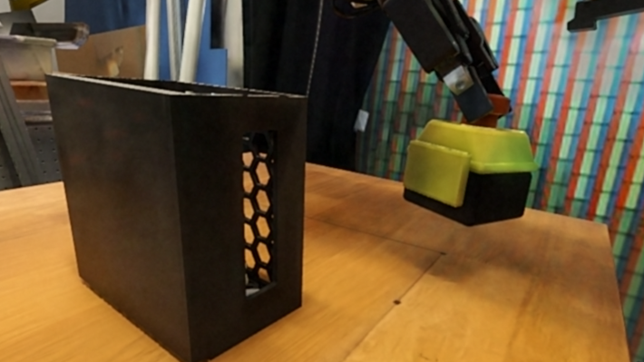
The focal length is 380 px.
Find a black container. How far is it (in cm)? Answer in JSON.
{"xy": [114, 161], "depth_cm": 19.2}
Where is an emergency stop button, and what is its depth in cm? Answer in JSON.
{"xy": [462, 181], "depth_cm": 27.3}
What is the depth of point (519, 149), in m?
0.30
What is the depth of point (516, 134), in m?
0.29
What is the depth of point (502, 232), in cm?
42.2
